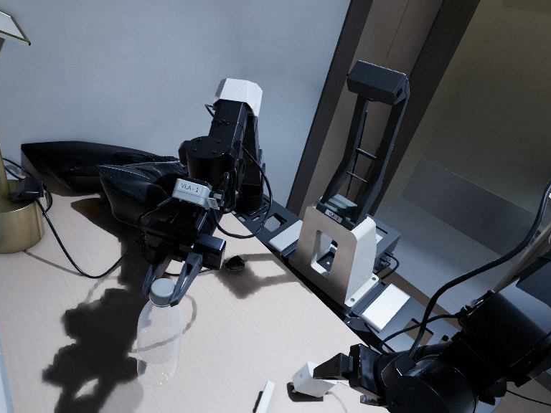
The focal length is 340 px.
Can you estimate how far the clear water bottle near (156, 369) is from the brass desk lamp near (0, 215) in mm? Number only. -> 427
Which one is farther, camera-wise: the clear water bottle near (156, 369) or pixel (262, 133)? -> pixel (262, 133)
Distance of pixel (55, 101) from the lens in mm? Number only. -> 811
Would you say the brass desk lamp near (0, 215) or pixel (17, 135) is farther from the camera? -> pixel (17, 135)
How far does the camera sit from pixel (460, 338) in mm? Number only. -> 327
